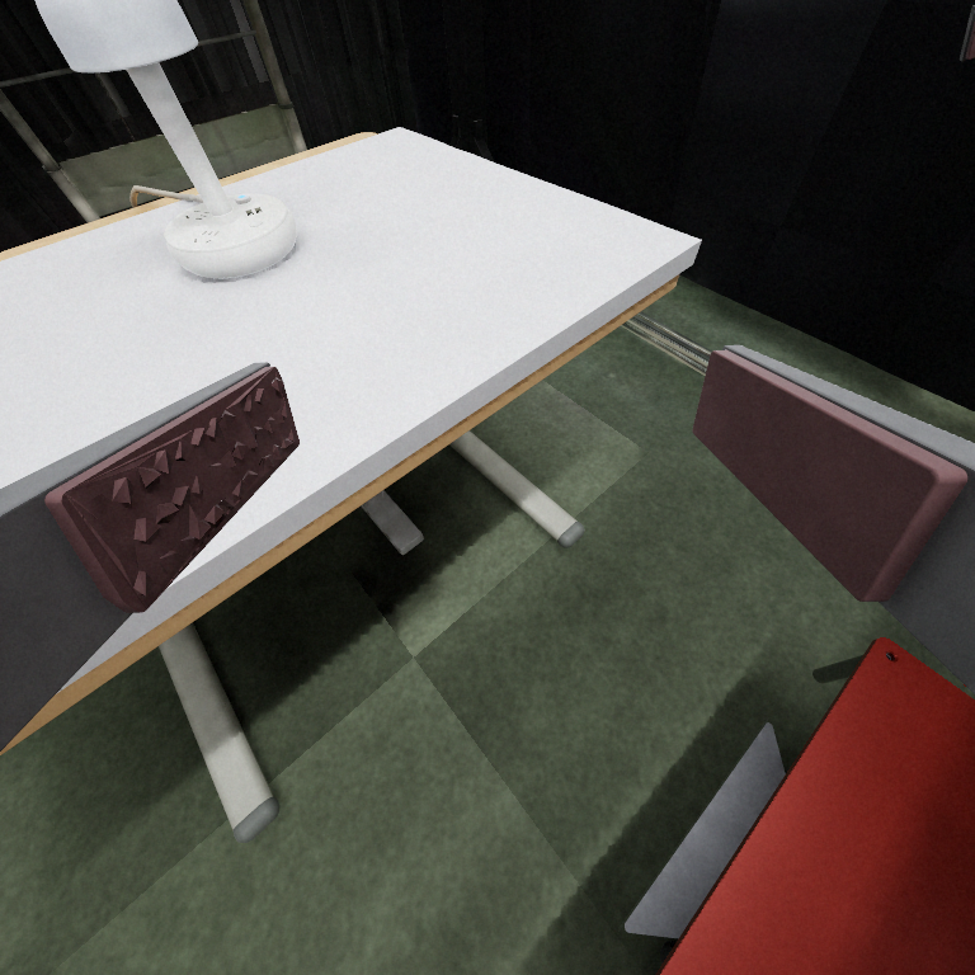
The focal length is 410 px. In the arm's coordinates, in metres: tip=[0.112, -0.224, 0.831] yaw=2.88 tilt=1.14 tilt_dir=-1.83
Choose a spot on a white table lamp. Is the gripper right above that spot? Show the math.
White table lamp: pixel (132, 43)
Where the gripper would land: (509, 712)
Gap right in the picture ≈ -0.237 m
Gap up in the picture ≈ 0.327 m
Picture right, in the arm's axes = (cos(yaw), sin(yaw)) = (cos(2.88), sin(2.88)) = (-0.966, 0.259)
Picture up, in the arm's axes = (-sin(yaw), cos(yaw)) = (-0.259, -0.966)
Move = gap right * picture right + gap up * picture up = -0.237 * (-0.966, 0.259) + 0.327 * (-0.259, -0.966) = (0.144, -0.377) m
Target = tip + move = (0.112, -0.224) + (0.144, -0.377) = (0.256, -0.601) m
Distance to move = sqrt(0.144^2 + (-0.377)^2) = 0.404 m
Lined up (within 0.02 m)? 0.404 >= 0.02, so no
